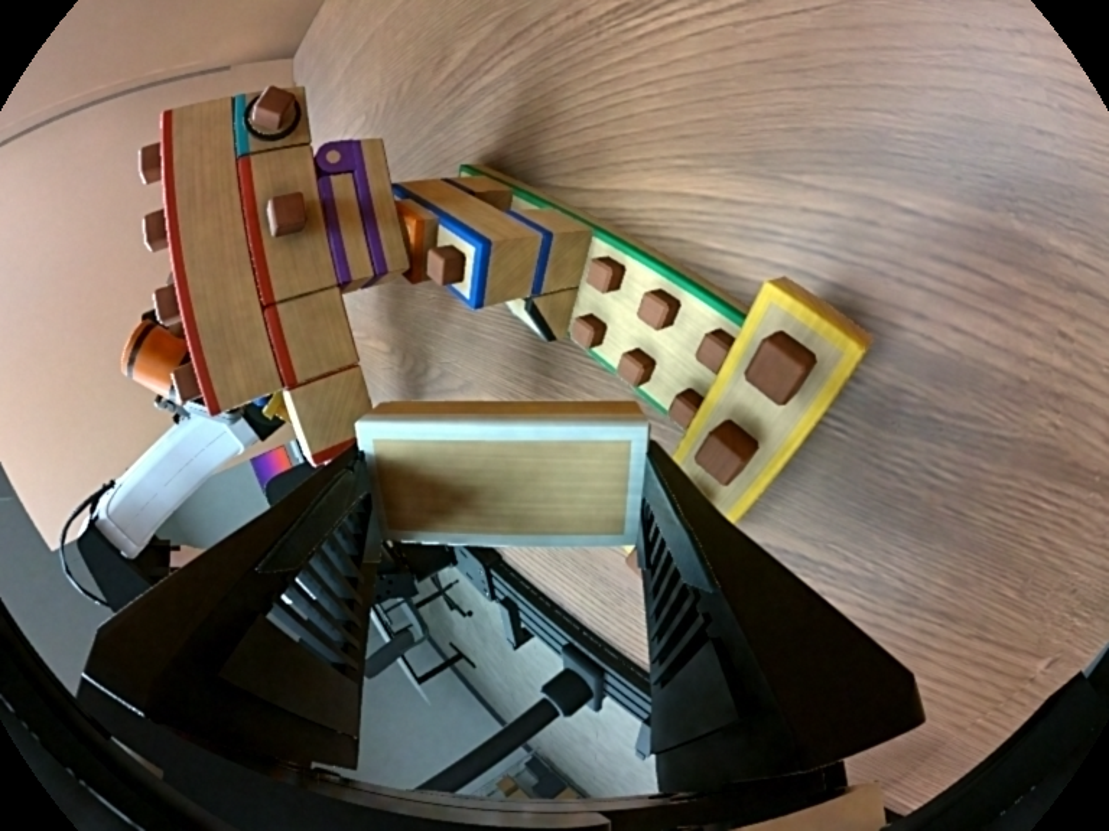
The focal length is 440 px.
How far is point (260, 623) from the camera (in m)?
0.050
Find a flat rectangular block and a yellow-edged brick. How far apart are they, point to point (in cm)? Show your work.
Flat rectangular block: at (572, 494), depth ≈ 9.3 cm
Yellow-edged brick: at (777, 336), depth ≈ 9.5 cm
Difference across the image ≈ 6.2 cm
Depth difference = 9.5 − 9.3 = 0.2 cm
Straight-line distance = √(difference across the image² + depth difference²) = √(6.2² + 0.2²) = 6.2 cm
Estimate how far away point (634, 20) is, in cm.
14.1
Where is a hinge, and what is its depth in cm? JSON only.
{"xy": [350, 208], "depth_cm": 14.9}
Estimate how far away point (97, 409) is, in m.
0.492
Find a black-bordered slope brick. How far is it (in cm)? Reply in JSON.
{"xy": [553, 322], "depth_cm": 21.7}
